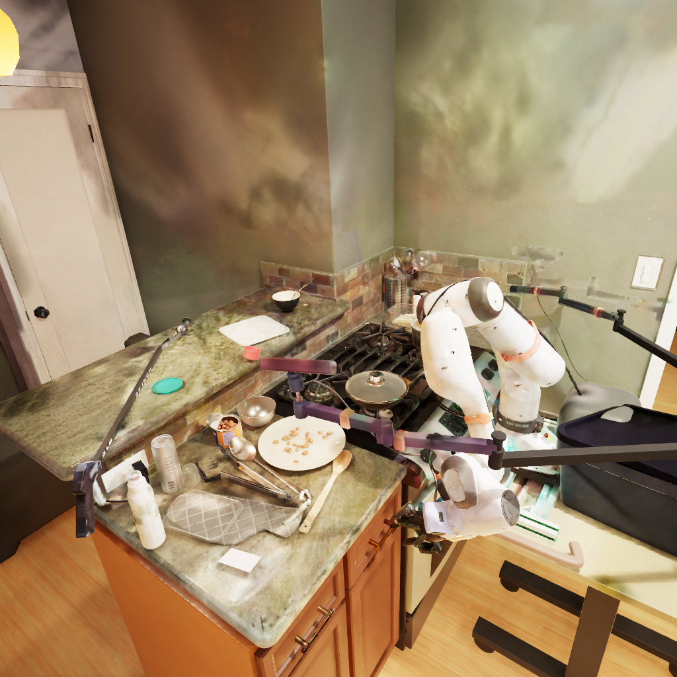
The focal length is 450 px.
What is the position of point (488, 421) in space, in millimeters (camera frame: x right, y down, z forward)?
(348, 192, 1047)

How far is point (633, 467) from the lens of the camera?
108.4cm

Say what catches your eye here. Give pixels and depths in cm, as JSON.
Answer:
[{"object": "grey oven mitt", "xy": [266, 513], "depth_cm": 110.5}, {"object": "tall drink can", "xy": [168, 467], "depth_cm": 115.2}, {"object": "white bottle", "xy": [145, 507], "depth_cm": 98.4}, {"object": "clear glass lid", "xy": [367, 383], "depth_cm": 142.5}, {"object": "dark pan", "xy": [407, 379], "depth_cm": 148.1}]

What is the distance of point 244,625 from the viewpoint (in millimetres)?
871

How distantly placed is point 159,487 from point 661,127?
1.946 metres

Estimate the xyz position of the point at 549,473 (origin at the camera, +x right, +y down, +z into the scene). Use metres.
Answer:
(0.612, 0.390, 1.310)

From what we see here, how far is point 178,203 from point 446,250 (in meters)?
1.365

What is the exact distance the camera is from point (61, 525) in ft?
7.516

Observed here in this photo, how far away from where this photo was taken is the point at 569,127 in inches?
65.74

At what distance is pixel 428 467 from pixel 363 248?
1.093m

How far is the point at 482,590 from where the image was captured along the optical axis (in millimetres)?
1879

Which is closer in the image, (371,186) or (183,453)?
(183,453)

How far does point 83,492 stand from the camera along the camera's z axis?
965 millimetres

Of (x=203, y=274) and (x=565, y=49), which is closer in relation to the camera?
(x=565, y=49)

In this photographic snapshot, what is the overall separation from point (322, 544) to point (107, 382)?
33.43 inches

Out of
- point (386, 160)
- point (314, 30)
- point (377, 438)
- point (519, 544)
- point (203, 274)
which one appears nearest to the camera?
point (377, 438)

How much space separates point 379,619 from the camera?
1.387 meters

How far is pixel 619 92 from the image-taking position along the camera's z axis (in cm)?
155.0
